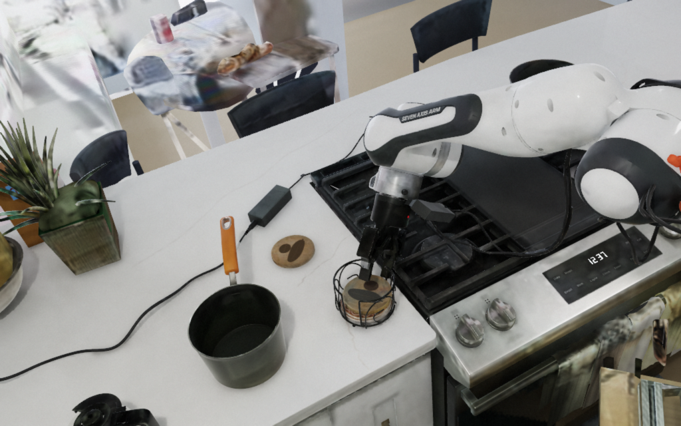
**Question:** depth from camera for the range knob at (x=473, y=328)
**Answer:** Approximately 102.4 cm

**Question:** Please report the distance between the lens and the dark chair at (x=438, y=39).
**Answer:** Approximately 203.0 cm

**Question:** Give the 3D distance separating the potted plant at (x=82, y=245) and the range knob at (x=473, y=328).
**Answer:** Approximately 87.7 cm

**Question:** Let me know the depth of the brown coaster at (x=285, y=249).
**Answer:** Approximately 128.6 cm

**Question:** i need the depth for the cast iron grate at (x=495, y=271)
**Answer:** Approximately 112.3 cm

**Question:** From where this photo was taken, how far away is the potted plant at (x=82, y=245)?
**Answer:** Approximately 127.5 cm

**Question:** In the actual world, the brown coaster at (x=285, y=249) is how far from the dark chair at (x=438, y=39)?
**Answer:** Approximately 113.5 cm

